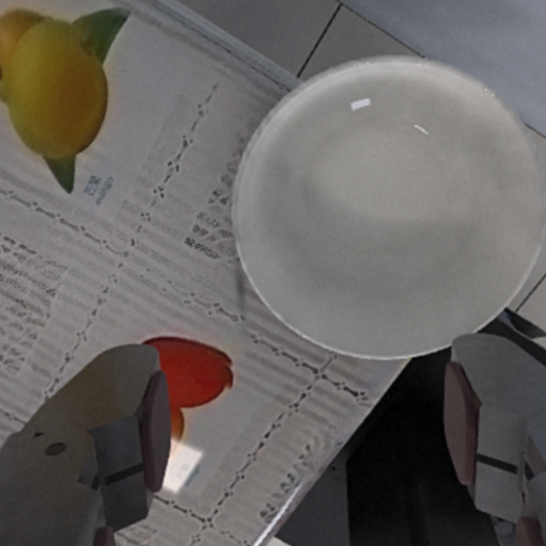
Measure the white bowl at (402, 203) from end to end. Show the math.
Real size ≈ 12.8 cm
Opposite edges: (278, 318), (500, 96)
Size in the image = √((500 - 278)² + (318 - 96)²) = 314 px
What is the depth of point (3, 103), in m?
0.29
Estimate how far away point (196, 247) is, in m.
0.30
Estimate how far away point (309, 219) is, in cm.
28.4
